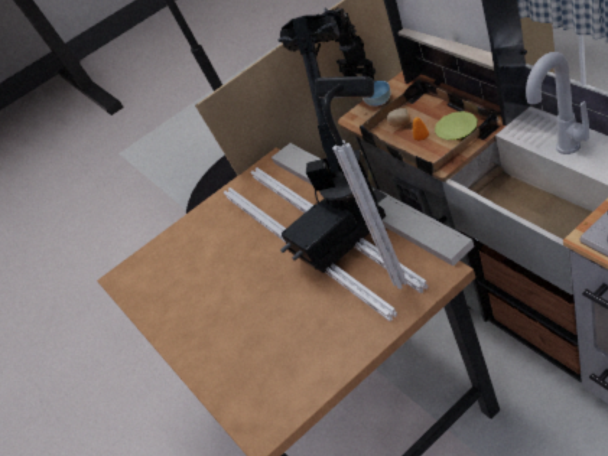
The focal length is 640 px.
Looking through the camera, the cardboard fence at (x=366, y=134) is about 1.56 metres away.
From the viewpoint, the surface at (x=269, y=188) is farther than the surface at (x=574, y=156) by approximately 0.30 metres.
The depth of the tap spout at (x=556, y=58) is 1.14 metres.
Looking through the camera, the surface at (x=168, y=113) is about 3.17 metres away.
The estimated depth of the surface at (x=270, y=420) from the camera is 1.10 metres.
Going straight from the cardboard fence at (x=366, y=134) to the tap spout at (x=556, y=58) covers 0.52 metres.
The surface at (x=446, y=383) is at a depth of 1.61 metres.
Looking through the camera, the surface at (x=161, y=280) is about 1.48 metres away.
